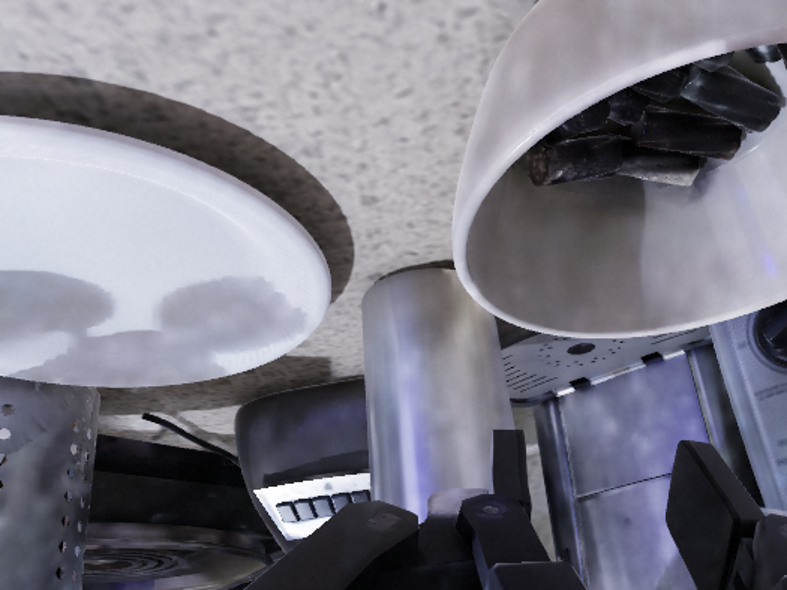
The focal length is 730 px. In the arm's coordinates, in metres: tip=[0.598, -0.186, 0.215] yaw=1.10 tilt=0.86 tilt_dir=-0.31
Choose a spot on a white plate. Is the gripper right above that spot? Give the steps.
White plate: at (110, 285)
Going straight down, the gripper lands at: (518, 60)
Offset right in the picture ≈ -0.184 m
Offset up in the picture ≈ -0.160 m
Picture right, in the arm's axes = (cos(yaw), sin(yaw)) = (cos(1.10), sin(1.10)) = (0.454, 0.891)
Picture up, in the arm's axes = (-sin(yaw), cos(yaw)) = (-0.891, 0.454)
Move = offset right × picture right + offset up × picture up = -0.184 × (0.454, 0.891) + (-0.160) × (-0.891, 0.454) = (0.059, -0.237) m
New position = tip + move = (0.598, -0.186) + (0.059, -0.237) = (0.657, -0.423) m
Distance to move = √(0.059² + (-0.237)²) = 0.244 m
Lined up (within 0.02 m)? 0.244 ≥ 0.02, so no
